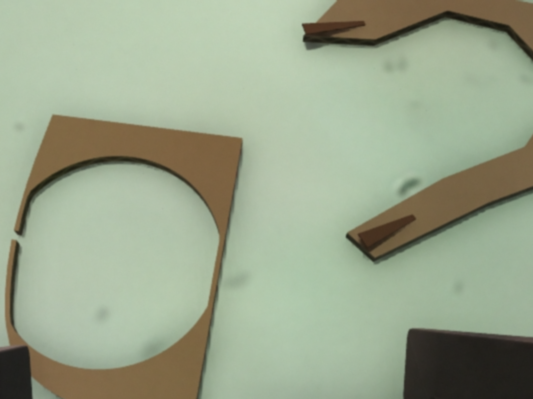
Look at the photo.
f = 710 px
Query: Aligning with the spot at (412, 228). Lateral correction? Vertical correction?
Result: Move 5 centimeters to the right and 1 centimeter up to align with the spot at (412, 228).
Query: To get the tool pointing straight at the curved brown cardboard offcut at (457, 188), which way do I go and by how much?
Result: 6 centimeters to the right and 2 centimeters up, roughly.
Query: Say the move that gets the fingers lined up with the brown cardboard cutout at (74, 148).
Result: 4 centimeters to the left and 3 centimeters up, roughly.
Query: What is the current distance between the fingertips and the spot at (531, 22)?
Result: I estimate 13 centimeters.
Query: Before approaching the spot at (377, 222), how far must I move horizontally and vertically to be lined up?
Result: 4 centimeters to the right and 1 centimeter up in the end effector's frame.
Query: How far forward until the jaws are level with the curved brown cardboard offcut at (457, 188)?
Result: 5 centimeters along the approach axis.
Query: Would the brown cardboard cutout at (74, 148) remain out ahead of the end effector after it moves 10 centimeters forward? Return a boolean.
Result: False
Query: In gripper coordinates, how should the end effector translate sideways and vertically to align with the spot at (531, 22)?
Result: In the gripper frame, pointing the fingers straight at the spot at (531, 22) calls for a shift of 8 centimeters to the right and 6 centimeters up.
